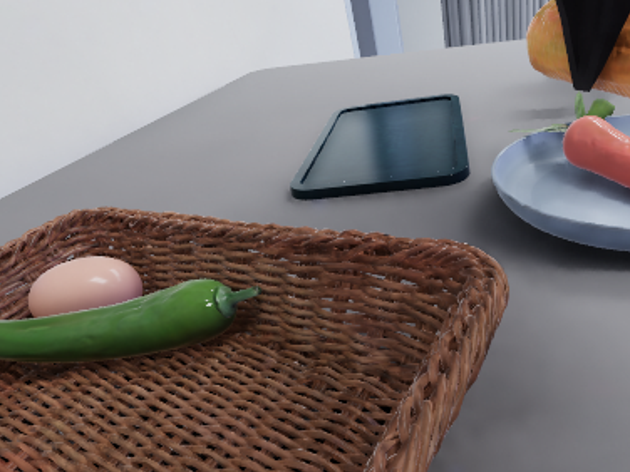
- Which is nearest the camera out of the green chili pepper seen at (123, 332) and pixel (548, 405)?
- pixel (548, 405)
- depth of pixel (37, 22)
[centimeters]
- The depth is 69.6 centimeters.
- Please report the distance between the lens and pixel (258, 121). [centimeters]
- Looks like 73.1 centimeters.
- So how far away from us is pixel (597, 149) in this picture, in centimeters?
- Maybe 33.2 centimeters.
